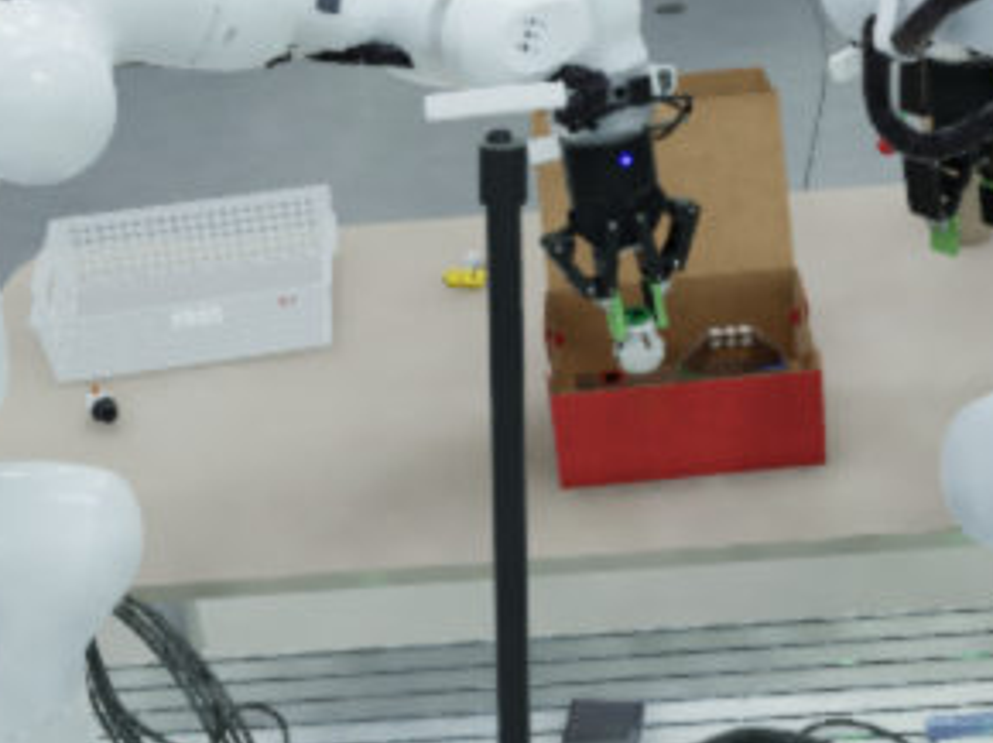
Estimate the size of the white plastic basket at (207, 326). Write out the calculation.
True size ≈ 31.0 cm
Edges: (34, 304), (331, 265)
Size in the image = √((331 − 34)² + (304 − 265)²) = 300 px
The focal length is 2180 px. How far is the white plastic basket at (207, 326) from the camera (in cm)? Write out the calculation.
Depth = focal length × true size / size in the image = 2180 × 31.0 / 300 = 225.3 cm
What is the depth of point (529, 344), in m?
2.080
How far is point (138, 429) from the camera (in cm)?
201.3
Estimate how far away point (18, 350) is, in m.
2.155
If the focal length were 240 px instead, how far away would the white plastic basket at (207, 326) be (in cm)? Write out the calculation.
Depth = focal length × true size / size in the image = 240 × 31.0 / 300 = 24.8 cm
